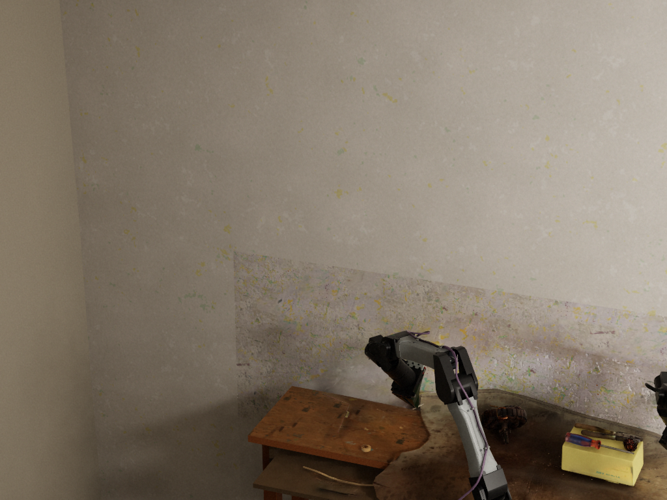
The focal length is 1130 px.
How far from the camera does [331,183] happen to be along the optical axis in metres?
3.459

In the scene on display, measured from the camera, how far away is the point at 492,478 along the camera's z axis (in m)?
2.844

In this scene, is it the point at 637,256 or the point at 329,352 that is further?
the point at 329,352

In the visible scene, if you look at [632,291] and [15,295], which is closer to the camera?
[632,291]

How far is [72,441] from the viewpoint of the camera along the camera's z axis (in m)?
4.032

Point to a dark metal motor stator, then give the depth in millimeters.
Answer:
[505,422], 3278 millimeters

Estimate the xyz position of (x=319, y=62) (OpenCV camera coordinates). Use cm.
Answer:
(-4.1, -55.5, 334.3)

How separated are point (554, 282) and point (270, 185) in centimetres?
92.9

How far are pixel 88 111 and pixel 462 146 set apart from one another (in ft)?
4.212

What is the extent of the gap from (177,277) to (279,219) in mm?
462

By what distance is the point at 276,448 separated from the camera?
11.160 ft

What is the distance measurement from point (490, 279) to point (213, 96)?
1027 millimetres

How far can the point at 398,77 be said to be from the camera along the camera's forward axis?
3.259 m

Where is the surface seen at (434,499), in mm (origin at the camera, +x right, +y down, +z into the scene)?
(277, 684, 3099)

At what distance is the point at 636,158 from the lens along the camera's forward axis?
10.032 feet

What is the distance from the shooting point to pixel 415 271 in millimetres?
3440

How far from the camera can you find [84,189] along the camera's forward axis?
12.633 ft

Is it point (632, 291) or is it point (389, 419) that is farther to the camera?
point (389, 419)

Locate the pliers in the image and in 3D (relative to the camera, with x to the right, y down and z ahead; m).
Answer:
(600,434), at (0.744, 0.514, 3.151)
